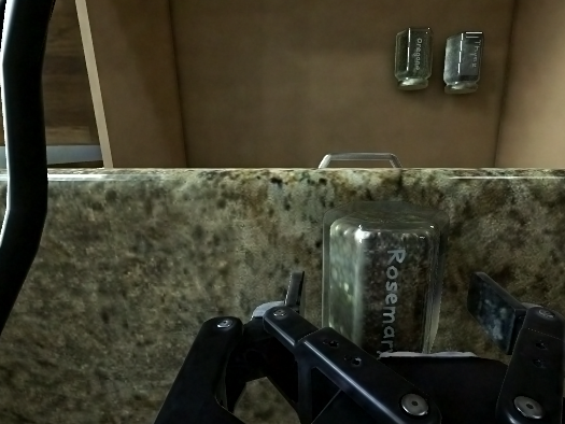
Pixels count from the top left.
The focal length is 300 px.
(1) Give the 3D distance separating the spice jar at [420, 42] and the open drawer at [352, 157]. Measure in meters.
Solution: 0.348 meters
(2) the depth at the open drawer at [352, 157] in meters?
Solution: 0.274 meters
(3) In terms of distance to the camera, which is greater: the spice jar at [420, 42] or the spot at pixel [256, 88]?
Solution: the spot at pixel [256, 88]
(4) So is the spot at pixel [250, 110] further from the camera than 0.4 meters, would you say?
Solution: yes
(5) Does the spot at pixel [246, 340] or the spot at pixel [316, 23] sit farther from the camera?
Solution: the spot at pixel [316, 23]
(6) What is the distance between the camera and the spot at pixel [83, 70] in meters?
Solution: 1.139 meters
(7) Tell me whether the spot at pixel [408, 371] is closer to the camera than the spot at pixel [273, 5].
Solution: yes
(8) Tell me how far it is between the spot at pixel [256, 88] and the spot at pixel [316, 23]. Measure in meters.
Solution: 0.161 meters
